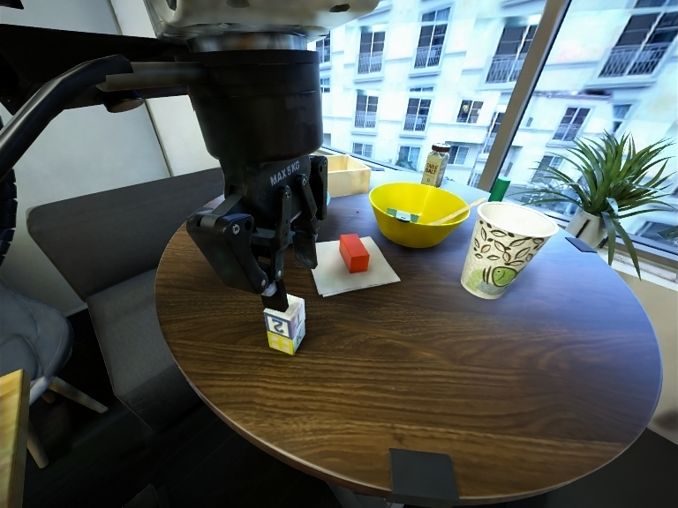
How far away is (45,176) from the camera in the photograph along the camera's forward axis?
123.9 cm

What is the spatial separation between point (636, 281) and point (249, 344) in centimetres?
108.5

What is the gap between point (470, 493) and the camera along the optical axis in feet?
0.621

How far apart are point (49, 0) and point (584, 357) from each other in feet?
6.582

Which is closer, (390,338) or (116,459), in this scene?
(390,338)

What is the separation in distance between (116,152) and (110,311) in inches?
34.81

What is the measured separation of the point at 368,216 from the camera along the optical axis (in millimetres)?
539

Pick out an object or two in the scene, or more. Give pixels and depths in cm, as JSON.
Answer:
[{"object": "red block", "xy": [352, 256], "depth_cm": 36.2}, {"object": "green potted plant", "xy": [598, 226], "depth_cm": 76.9}, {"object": "white patterned paper cup", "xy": [510, 249], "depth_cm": 29.6}]

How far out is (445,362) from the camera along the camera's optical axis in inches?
10.83

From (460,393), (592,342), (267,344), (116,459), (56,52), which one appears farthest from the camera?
(116,459)

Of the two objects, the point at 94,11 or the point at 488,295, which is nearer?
the point at 488,295

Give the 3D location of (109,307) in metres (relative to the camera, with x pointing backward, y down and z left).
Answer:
(-1.116, 0.234, 1.009)

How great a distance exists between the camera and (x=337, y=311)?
0.324 metres

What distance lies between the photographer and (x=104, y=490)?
93.7 centimetres

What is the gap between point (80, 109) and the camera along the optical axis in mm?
1227

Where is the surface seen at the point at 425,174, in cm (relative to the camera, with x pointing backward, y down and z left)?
(-68.1, -21.4, -23.0)

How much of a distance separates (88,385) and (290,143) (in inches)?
69.10

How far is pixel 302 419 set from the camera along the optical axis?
8.79 inches
